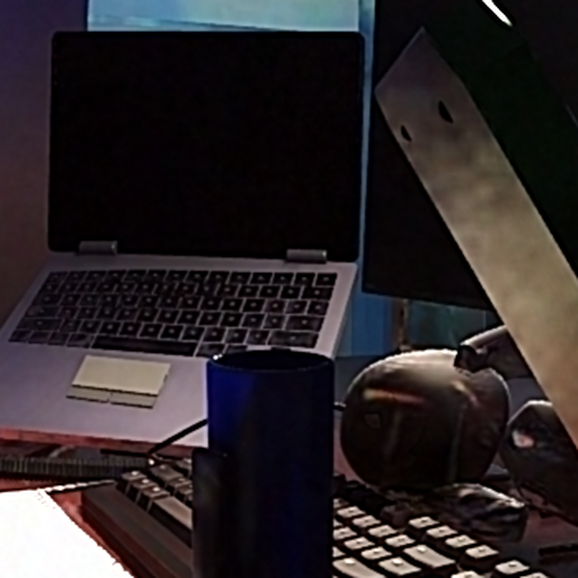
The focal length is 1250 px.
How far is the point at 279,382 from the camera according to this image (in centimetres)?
9.7

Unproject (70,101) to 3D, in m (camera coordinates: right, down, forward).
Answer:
(-0.205, -0.175, 1.157)

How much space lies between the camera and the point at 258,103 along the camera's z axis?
1099mm

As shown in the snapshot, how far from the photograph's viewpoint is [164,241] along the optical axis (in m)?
1.15

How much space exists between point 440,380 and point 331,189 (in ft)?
1.24

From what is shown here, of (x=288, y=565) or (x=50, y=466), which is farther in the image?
(x=50, y=466)

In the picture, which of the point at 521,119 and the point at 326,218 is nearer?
the point at 521,119

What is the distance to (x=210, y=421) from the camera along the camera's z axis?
0.10 meters

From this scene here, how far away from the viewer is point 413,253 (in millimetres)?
1005

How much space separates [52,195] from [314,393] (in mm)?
1106

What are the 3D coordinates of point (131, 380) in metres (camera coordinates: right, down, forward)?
(-0.125, 0.072, 0.998)

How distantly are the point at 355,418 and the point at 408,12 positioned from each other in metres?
0.42

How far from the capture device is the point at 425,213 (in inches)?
39.08

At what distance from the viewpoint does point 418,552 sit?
64.5 centimetres

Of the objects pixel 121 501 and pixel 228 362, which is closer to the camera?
pixel 228 362

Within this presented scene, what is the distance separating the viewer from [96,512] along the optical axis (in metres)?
0.81

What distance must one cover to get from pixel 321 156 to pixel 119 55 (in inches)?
8.42

